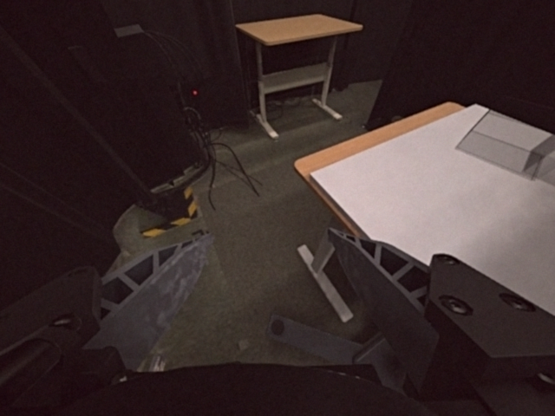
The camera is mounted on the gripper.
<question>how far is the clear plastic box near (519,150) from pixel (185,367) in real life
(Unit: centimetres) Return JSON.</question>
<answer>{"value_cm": 78.2}</answer>
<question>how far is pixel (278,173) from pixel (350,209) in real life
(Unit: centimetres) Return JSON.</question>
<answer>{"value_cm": 110.4}</answer>
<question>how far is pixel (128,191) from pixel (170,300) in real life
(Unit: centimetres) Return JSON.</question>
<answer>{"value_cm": 135.8}</answer>
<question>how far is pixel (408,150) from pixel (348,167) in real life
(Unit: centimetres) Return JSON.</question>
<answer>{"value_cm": 21.6}</answer>
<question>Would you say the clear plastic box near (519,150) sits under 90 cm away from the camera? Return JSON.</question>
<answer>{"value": true}</answer>
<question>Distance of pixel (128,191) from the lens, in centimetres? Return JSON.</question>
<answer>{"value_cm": 110.4}</answer>
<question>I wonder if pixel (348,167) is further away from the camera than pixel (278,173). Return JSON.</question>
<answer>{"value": false}</answer>
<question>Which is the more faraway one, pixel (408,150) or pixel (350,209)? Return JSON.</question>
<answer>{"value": "pixel (408,150)"}</answer>
